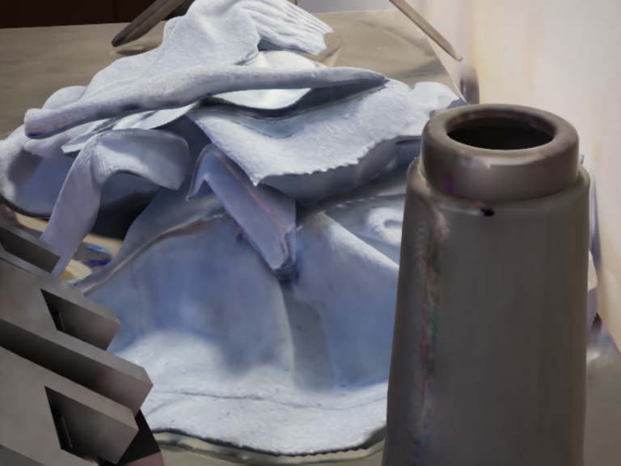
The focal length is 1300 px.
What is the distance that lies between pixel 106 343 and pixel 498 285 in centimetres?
10.1

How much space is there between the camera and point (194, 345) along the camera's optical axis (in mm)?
432

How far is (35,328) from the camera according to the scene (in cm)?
18.8

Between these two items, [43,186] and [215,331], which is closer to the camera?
[215,331]

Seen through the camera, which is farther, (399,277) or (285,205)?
(285,205)

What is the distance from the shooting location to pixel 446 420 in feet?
0.987

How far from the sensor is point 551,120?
295mm

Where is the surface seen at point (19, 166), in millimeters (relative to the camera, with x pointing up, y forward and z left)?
(27, 533, 119)

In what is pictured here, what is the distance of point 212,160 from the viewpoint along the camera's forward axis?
447 millimetres

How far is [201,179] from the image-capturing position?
0.447 m

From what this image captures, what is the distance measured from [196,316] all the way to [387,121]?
0.304 feet

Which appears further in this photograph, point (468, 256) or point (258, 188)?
point (258, 188)

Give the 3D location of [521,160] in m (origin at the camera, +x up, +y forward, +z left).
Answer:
(0.015, 0.276, -0.045)

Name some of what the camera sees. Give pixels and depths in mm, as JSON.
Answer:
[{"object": "thread cone", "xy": [526, 280], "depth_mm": 284}]

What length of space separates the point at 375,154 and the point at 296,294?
5.8cm

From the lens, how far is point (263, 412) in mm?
401

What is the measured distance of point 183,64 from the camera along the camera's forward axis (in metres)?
0.501

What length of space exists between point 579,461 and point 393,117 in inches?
6.42
